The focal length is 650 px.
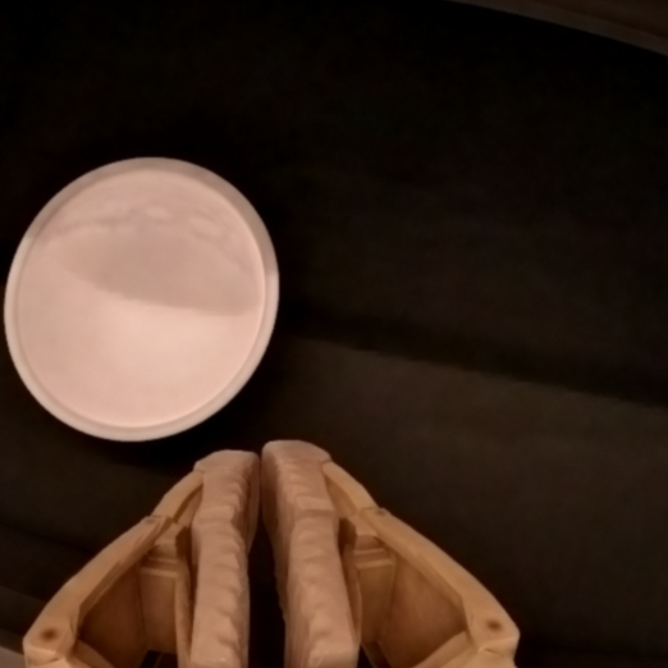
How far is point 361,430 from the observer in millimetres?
328

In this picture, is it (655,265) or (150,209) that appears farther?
(655,265)

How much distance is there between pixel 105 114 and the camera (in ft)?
1.179

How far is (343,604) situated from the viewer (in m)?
0.095

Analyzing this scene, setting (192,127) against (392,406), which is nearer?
(392,406)

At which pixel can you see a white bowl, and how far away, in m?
(111, 328), 0.323 m

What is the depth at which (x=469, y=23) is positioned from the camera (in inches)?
14.53

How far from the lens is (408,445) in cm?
32.7

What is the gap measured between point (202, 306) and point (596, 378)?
211 mm

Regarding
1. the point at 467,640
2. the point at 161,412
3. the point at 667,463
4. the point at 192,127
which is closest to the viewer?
the point at 467,640

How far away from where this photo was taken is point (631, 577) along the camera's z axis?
1.033 ft

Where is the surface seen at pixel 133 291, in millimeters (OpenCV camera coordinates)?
(-104, -23, 328)

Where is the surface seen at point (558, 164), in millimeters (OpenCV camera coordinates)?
(130, -96, 353)

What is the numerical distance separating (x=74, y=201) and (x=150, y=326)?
0.253 ft

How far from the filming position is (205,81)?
0.362 meters

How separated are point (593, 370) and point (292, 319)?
0.536 feet

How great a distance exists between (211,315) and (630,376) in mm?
226

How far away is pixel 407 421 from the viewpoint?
329 mm
